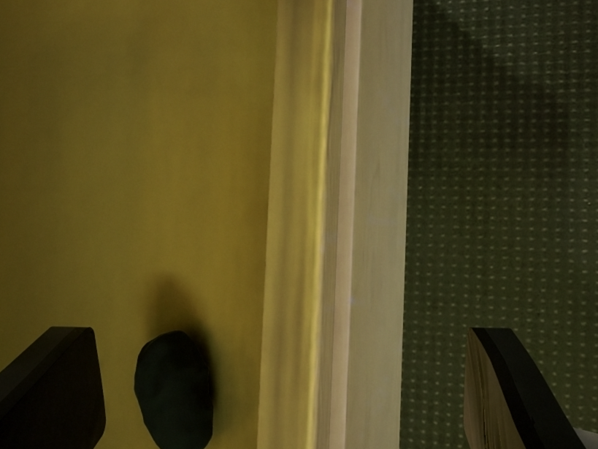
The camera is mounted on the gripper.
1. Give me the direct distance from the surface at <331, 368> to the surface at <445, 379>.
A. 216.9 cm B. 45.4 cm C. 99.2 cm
C.
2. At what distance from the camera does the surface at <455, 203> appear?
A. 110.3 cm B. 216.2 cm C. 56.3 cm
A.
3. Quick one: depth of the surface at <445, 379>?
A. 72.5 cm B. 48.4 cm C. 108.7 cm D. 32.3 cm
C.
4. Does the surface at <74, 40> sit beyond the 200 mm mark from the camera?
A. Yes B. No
A.
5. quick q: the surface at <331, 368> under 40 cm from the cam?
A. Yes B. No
A.
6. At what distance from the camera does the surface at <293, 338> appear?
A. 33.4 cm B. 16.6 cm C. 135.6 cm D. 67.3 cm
B.
